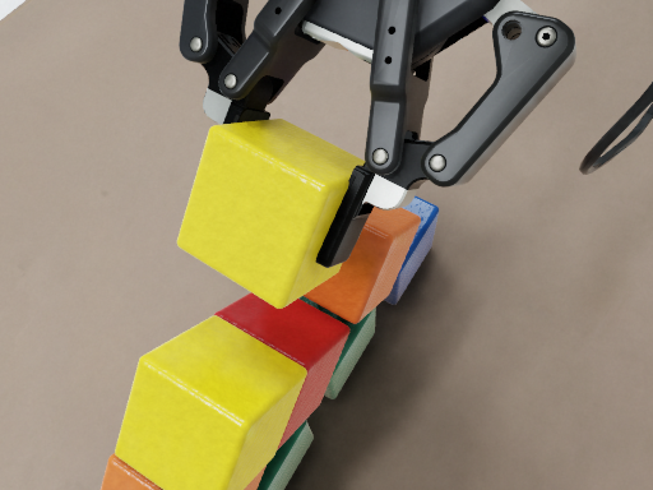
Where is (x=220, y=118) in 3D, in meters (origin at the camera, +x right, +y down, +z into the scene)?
(-0.039, -0.047, 0.228)

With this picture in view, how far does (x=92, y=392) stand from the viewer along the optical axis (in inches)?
14.23

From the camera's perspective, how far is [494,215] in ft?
1.31

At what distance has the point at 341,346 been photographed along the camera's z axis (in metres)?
0.29

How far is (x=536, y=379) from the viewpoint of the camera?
349 mm

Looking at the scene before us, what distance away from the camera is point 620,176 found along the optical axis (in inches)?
15.97

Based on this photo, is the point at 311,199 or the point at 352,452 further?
the point at 352,452

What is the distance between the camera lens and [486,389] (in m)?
0.35

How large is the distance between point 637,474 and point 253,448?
8.58 inches

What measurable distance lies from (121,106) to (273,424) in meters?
0.31

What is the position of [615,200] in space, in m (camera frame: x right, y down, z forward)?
(0.186, -0.028, 0.398)

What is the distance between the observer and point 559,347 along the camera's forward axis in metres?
0.36

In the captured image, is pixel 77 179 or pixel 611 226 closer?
pixel 611 226

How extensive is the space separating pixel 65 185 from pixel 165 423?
0.26m

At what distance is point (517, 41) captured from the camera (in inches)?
7.15

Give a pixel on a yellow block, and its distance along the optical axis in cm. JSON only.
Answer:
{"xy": [254, 200], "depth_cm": 20.7}

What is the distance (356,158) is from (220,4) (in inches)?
3.11

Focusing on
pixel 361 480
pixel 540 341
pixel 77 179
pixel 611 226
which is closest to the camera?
pixel 361 480
